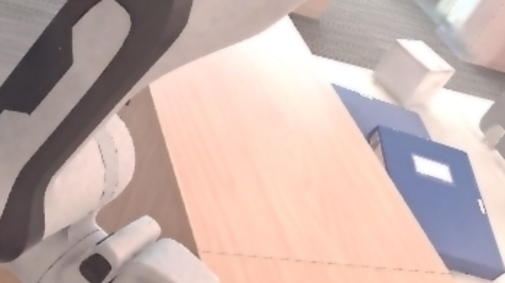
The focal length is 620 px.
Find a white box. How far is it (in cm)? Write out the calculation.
Position in the image: (411, 68)
Edge pixels: (387, 52), (436, 94)
Size in the image = sqrt((436 - 387)**2 + (94 - 52)**2) = 65 px
True size ~ 18.0 cm
Distance = focal length * true size / size in the image = 620 * 18.0 / 65 = 171.7 cm
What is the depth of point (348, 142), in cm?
107.3
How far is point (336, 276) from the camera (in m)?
0.80
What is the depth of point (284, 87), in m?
1.13
